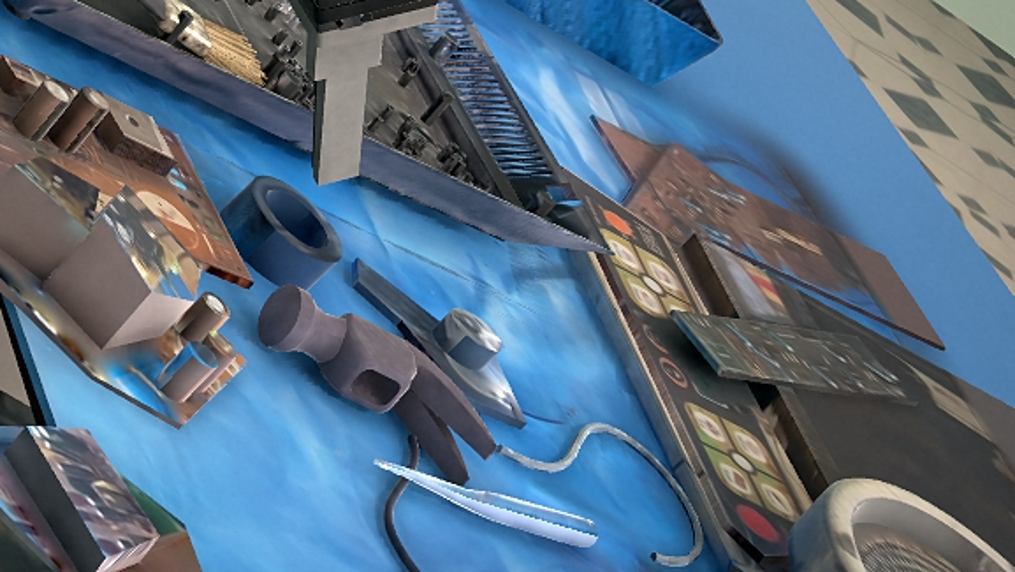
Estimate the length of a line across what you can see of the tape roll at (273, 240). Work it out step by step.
Actual span ≈ 4.9 cm
Edges: (239, 192), (322, 276)
Apparent span = √((322 - 239)² + (276 - 192)²) = 118 px
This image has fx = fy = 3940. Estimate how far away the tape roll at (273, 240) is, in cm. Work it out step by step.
Distance = focal length · actual span / apparent span = 3940 · 4.9 / 118 = 163.6 cm
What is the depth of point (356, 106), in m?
1.172
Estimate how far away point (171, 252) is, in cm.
151.3
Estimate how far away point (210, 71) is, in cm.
167.6
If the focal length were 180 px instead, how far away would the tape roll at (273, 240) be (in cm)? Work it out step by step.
Distance = focal length · actual span / apparent span = 180 · 4.9 / 118 = 7.5 cm
